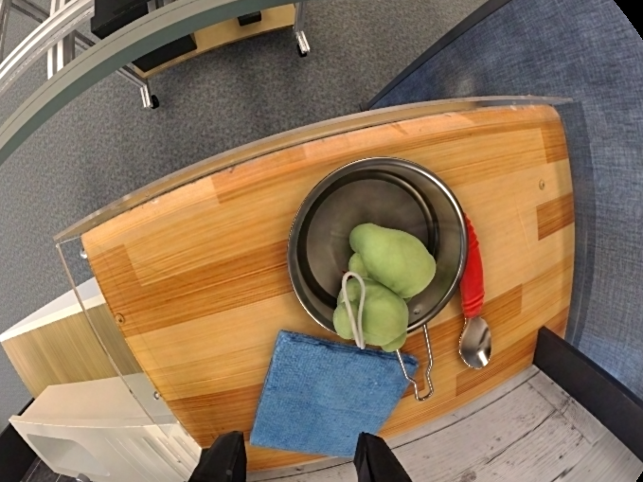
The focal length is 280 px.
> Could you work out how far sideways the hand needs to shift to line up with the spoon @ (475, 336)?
Around 13.8cm to the right.
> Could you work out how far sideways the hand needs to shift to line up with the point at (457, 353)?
Around 12.5cm to the right.
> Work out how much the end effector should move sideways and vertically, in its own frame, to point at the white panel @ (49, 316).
It's 37.1cm to the left and 2.0cm down.
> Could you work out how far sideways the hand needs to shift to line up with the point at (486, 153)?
Around 12.7cm to the right.
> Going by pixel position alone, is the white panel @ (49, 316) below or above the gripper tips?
In the 2D image, the white panel @ (49, 316) is above the gripper tips.
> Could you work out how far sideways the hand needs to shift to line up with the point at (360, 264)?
Around 3.0cm to the right.
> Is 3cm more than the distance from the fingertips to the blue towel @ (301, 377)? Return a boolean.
False
